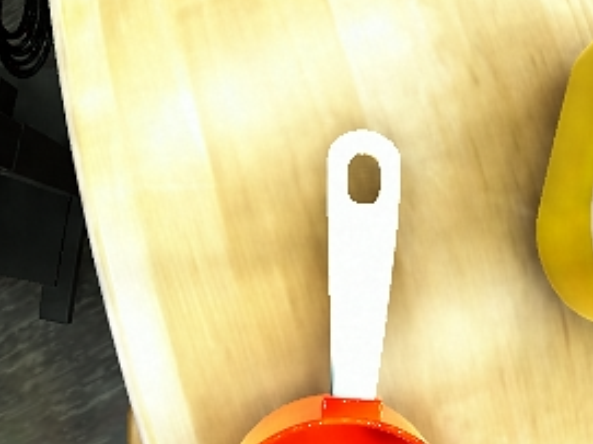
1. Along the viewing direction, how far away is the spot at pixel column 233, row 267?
17.5 cm, roughly.
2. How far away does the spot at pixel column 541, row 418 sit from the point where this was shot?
Roughly 17.0 cm.
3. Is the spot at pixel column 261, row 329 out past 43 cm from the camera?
no
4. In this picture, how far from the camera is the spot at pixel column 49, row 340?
Approximately 113.4 cm.
